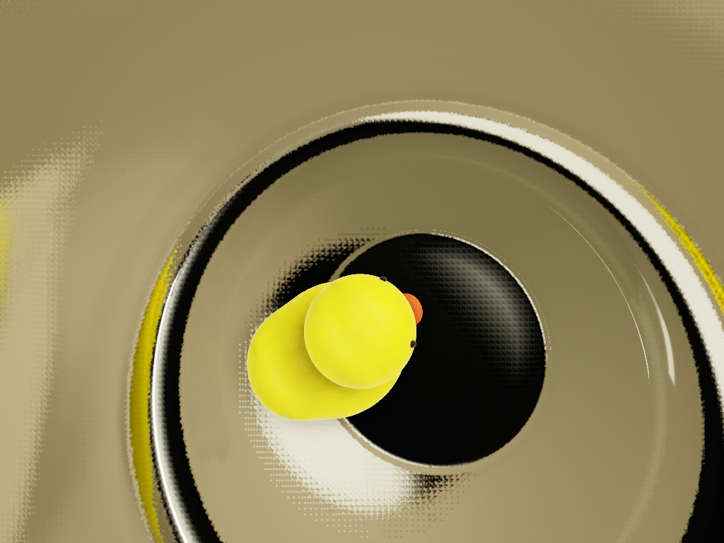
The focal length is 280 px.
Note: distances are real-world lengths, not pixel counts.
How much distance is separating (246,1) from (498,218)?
0.345 ft

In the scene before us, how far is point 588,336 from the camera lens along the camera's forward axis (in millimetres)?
97

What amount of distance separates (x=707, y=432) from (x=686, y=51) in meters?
0.113

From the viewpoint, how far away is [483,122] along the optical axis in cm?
12.0

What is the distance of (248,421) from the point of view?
0.296 feet

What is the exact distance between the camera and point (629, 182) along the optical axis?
106 millimetres

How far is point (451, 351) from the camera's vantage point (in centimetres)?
9.6

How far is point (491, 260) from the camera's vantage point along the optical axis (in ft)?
0.345

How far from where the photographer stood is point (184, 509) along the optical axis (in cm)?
8.3

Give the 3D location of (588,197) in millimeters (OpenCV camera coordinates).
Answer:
(92, -30, 114)

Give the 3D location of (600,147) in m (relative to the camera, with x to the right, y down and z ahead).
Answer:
(0.092, -0.048, 0.107)

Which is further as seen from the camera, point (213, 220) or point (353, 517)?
point (213, 220)

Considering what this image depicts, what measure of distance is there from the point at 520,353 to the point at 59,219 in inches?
5.33

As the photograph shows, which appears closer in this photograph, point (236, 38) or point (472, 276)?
point (236, 38)

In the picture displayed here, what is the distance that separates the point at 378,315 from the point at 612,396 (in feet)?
0.301

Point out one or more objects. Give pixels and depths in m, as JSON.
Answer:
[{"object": "yellow rubber duck", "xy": [319, 351], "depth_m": 0.058}]

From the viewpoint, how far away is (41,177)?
0.061 m

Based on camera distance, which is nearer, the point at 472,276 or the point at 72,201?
the point at 72,201
